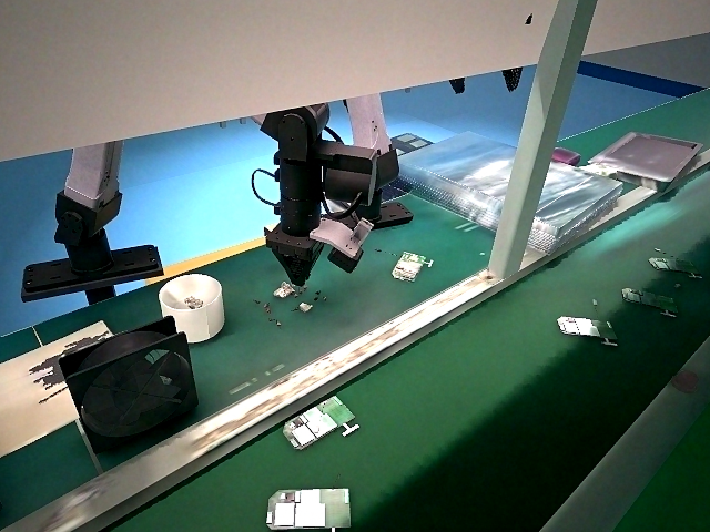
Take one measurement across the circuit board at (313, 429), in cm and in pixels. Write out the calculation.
Actual size ≈ 9.0 cm
Opposite edges: (289, 443), (349, 410)
Apparent size = √((349 - 289)² + (443 - 410)²) = 68 px
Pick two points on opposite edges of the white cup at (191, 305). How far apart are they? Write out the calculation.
Actual size ≈ 10.4 cm
Opposite edges: (188, 274), (195, 342)
Apparent size = √((195 - 188)² + (342 - 274)²) = 68 px
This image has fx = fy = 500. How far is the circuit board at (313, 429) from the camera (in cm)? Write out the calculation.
Depth = focal length · actual size / apparent size = 500 · 9.0 / 68 = 66.2 cm
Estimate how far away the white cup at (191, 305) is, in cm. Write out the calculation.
Depth = focal length · actual size / apparent size = 500 · 10.4 / 68 = 76.5 cm
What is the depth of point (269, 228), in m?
1.651
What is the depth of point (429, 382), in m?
0.708
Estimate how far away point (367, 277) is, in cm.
87.6
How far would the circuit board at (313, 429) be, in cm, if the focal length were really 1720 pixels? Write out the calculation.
Depth = focal length · actual size / apparent size = 1720 · 9.0 / 68 = 227.6 cm
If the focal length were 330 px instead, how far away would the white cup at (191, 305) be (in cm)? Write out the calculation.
Depth = focal length · actual size / apparent size = 330 · 10.4 / 68 = 50.5 cm
